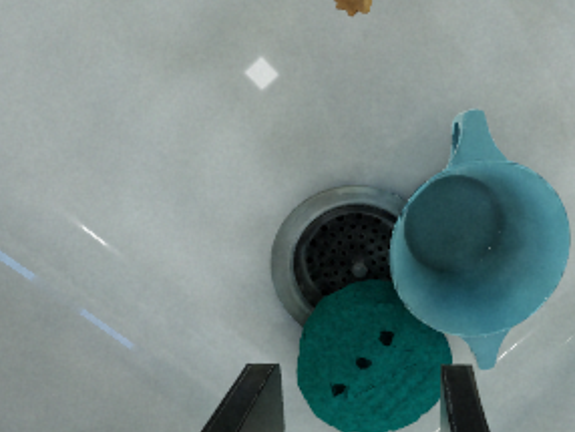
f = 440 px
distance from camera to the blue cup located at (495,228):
0.258 m.
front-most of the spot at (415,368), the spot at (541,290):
The spot at (541,290).
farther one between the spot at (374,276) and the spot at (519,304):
The spot at (374,276).
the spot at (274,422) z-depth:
0.098 m.
